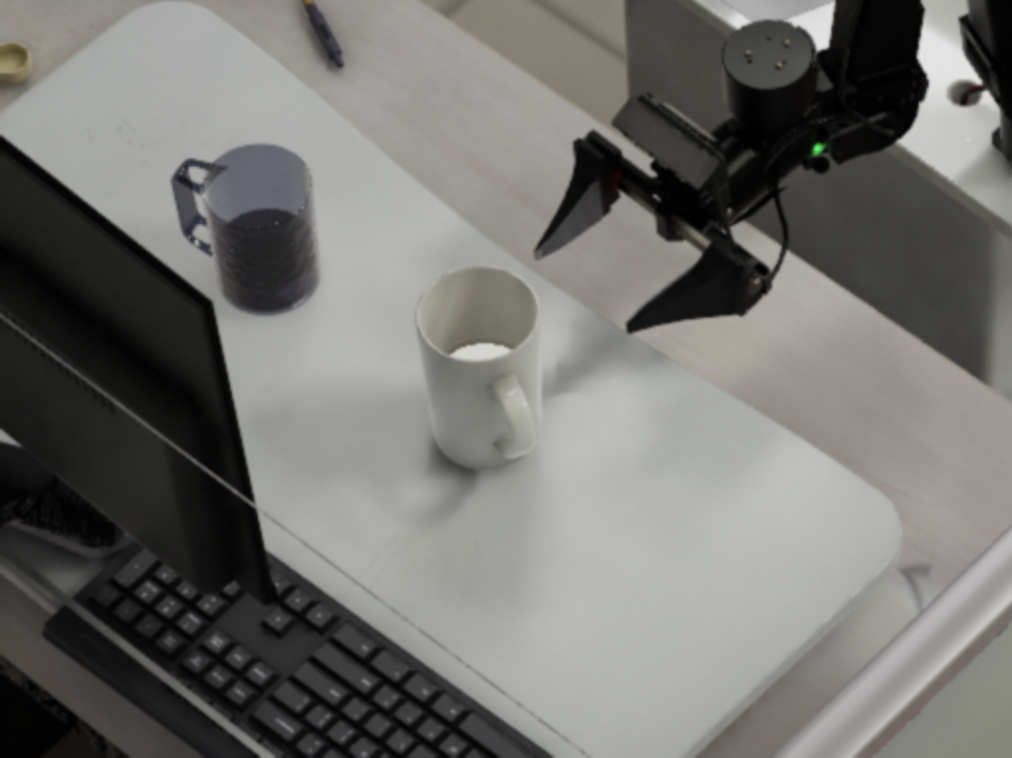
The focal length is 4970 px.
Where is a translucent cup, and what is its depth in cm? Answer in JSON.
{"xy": [274, 252], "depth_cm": 337.4}
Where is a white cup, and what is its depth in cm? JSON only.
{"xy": [479, 356], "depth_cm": 334.1}
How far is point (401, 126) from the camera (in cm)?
361.0
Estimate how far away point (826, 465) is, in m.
3.348
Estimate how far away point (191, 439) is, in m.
3.029
